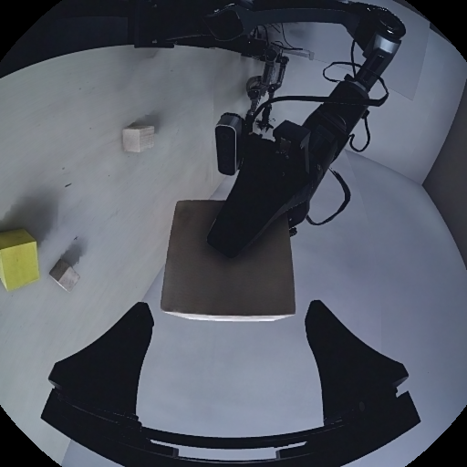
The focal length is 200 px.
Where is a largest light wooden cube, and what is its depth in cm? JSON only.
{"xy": [196, 263], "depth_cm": 12.0}
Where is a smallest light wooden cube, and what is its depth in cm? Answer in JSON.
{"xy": [66, 282], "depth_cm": 25.7}
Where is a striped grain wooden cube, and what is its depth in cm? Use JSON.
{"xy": [136, 139], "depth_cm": 33.7}
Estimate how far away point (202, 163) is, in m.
0.784
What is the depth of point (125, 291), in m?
0.510
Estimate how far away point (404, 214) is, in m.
1.103
